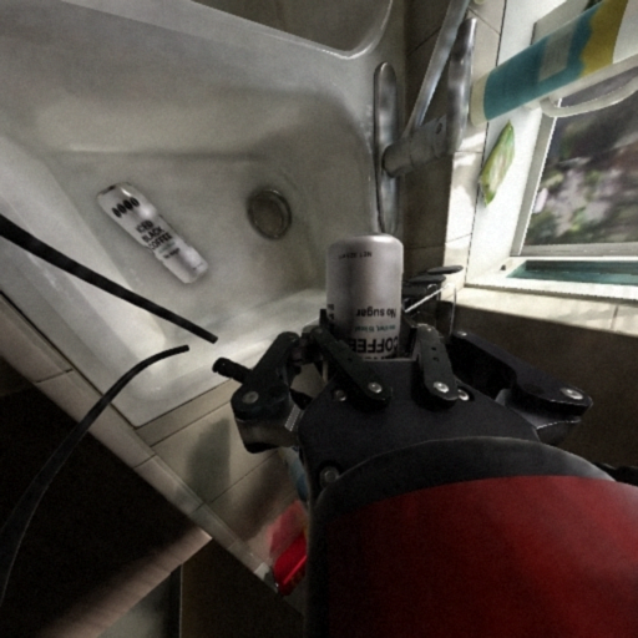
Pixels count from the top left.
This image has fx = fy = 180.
(1) Give me the direct distance from the grey metal dish rack near (439, 309) to the spot at pixel (219, 276). No need to be exact.
Solution: 20 in
(2) Give me the direct distance from the green packet near (504, 145) to the spot at pixel (510, 394). No need to be exact.
Solution: 21 in
(3) Give me the direct distance from the silver can near (192, 263) to the spot at pixel (388, 343). No need to be exact.
Solution: 14 in
(4) Give me the direct distance from the spot at pixel (380, 71) to the faucet near (394, 165). No need to be exact.
Solution: 5 in
